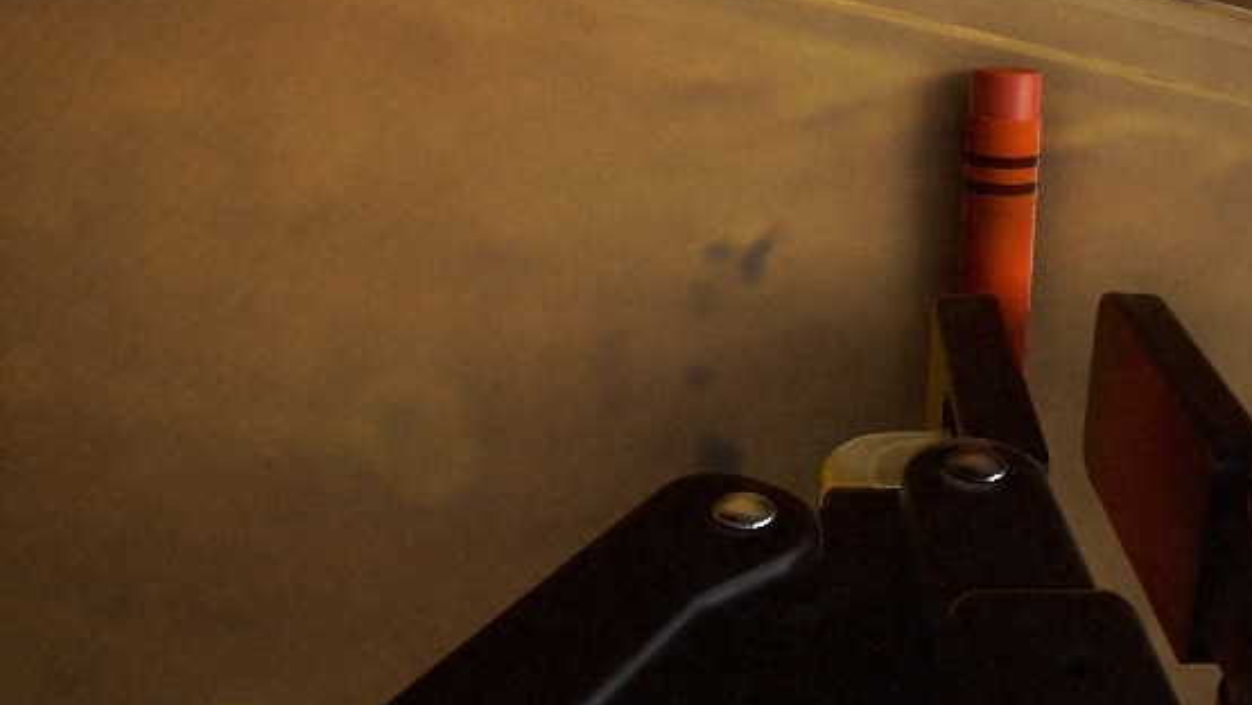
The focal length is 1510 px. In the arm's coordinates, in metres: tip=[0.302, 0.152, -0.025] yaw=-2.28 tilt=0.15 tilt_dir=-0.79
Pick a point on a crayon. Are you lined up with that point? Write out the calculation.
Crayon: at (988, 161)
Spot straight below the gripper: (1025, 356)
Gap right in the picture ≈ -0.005 m
Gap up in the picture ≈ 0.023 m
Picture right, in the arm's axes = (cos(yaw), sin(yaw)) = (cos(-2.28), sin(-2.28)) = (-0.651, -0.759)
Picture up, in the arm's axes = (-sin(yaw), cos(yaw)) = (0.759, -0.651)
Move = gap right × picture right + gap up × picture up = -0.005 × (-0.651, -0.759) + 0.023 × (0.759, -0.651) = (0.021, -0.011) m
Goal = tip + move = (0.302, 0.152) + (0.021, -0.011) = (0.323, 0.141) m
Distance to move = √(0.021² + (-0.011)²) = 0.024 m
Lined up (within 0.02 m)? 0.024 ≥ 0.02, so no
